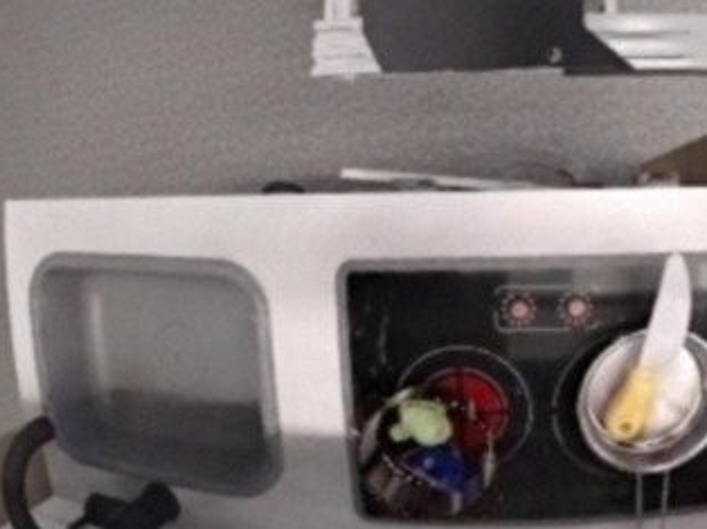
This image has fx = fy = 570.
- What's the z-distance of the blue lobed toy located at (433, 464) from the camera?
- 344 millimeters
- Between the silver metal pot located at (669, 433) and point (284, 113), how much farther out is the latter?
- 773 millimeters
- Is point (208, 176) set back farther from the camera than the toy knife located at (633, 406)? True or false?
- True
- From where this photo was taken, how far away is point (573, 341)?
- 347 millimeters
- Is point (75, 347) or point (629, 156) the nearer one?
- Point (75, 347)
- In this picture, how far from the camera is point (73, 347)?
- 504 millimeters
